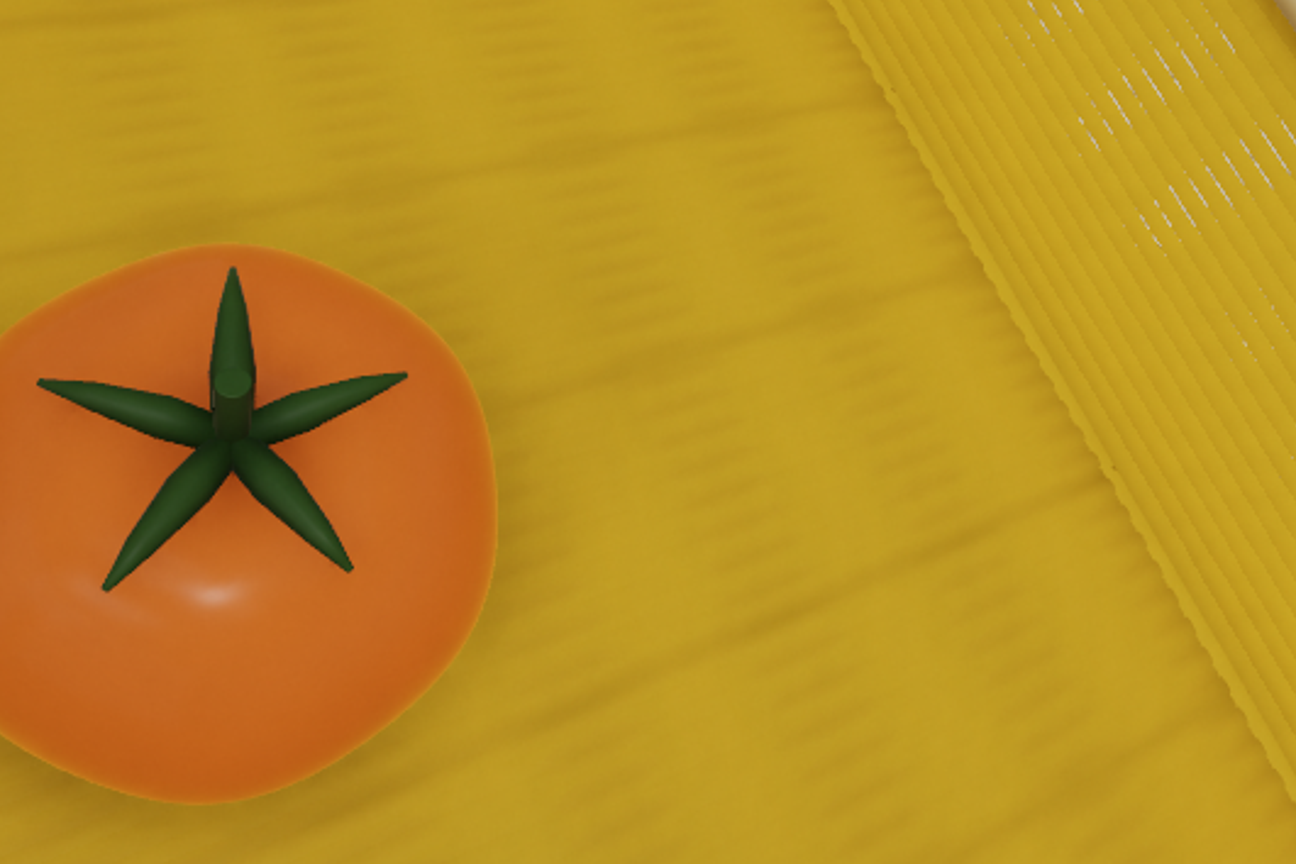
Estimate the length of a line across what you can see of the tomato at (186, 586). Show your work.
Actual size ≈ 5.9 cm
Endpoints: (119, 790), (298, 254)
Size in the image = √((298 − 119)² + (790 − 254)²) = 565 px
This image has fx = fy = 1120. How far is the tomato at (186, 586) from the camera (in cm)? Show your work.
Depth = focal length × actual size ÷ size in the image = 1120 × 5.9 ÷ 565 = 11.7 cm
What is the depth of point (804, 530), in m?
0.189
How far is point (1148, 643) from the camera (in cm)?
20.0
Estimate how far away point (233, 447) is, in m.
0.114
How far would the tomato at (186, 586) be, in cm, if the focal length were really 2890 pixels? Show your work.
Depth = focal length × actual size ÷ size in the image = 2890 × 5.9 ÷ 565 = 30.2 cm
